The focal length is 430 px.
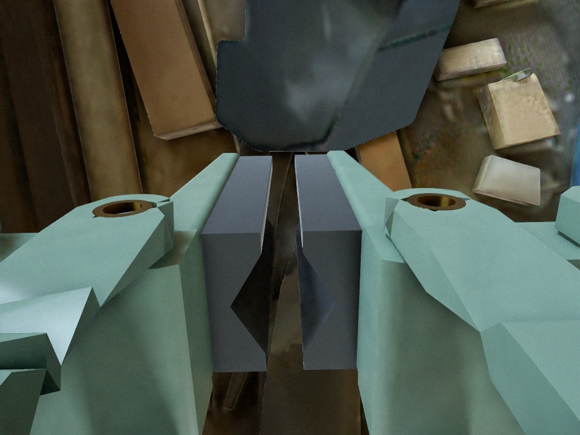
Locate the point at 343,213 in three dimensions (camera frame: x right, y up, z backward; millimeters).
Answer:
(8, 1, -60)

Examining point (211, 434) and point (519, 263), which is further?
point (211, 434)

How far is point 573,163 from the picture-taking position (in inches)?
7.69

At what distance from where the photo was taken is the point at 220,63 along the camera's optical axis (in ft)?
0.609

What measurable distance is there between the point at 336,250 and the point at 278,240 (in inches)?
5.86

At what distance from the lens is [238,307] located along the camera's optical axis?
0.060 meters

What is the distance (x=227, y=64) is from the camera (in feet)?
0.609

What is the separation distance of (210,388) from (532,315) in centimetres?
4.4

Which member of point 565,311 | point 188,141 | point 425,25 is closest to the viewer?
point 565,311

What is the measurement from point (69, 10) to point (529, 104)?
203 millimetres

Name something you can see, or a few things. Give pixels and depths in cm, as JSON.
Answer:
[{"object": "square offcut", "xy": [523, 118], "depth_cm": 18.6}, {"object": "slanted offcut", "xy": [508, 184], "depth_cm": 19.1}, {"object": "narrow offcut", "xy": [451, 64], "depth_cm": 19.1}, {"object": "thin wooden stick", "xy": [204, 9], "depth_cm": 20.1}]

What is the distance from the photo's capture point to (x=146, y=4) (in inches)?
7.48

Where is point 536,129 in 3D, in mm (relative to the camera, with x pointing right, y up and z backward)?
(107, 38, -186)

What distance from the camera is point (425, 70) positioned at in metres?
0.184

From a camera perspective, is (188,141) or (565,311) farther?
(188,141)

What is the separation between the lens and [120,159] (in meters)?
0.188

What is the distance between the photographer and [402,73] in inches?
7.26

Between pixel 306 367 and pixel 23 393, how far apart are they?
44mm
